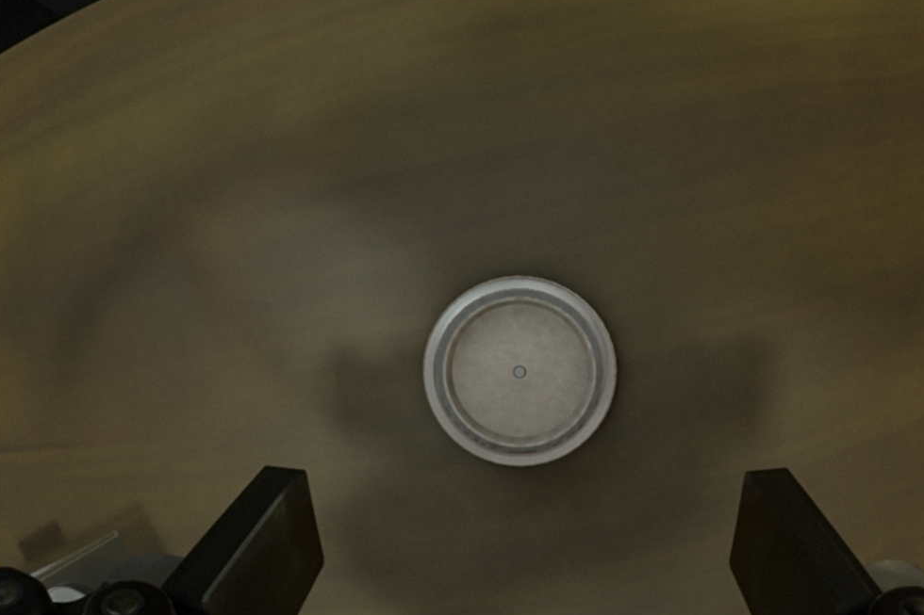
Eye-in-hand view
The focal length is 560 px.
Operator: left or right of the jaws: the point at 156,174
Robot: Compared with the jaws, the point at 156,174 is off to the left.
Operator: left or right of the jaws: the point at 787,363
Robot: Compared with the jaws, the point at 787,363 is off to the right.
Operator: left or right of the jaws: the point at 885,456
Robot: Compared with the jaws, the point at 885,456 is off to the right.
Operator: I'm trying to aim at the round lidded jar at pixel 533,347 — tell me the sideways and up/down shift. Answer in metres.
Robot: The alignment correction needed for the round lidded jar at pixel 533,347 in the gripper's own frame is 0.001 meters to the right and 0.006 meters up.
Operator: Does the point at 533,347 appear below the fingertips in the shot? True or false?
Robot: False.
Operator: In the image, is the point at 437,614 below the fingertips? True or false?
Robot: True.
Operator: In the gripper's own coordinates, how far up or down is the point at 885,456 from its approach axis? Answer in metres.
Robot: The gripper's vertical error to the point at 885,456, expressed in its own frame, is 0.048 meters down.
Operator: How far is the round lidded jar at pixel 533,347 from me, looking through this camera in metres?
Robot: The camera sees the round lidded jar at pixel 533,347 at a depth of 0.172 meters.
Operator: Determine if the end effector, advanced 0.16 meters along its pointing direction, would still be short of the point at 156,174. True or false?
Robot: False
